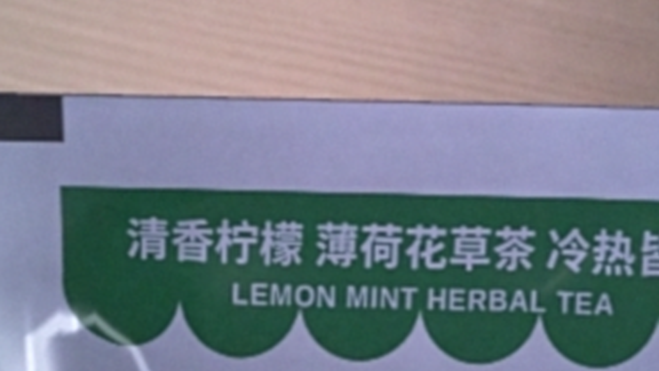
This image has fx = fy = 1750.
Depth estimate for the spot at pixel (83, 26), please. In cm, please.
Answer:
~31.9cm
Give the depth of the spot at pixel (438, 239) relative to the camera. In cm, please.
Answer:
~14.1cm
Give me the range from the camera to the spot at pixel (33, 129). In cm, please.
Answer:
~13.8cm
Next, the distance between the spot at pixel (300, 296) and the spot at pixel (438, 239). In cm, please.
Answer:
~1.2cm
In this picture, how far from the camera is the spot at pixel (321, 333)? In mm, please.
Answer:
~141mm
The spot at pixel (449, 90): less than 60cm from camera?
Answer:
yes
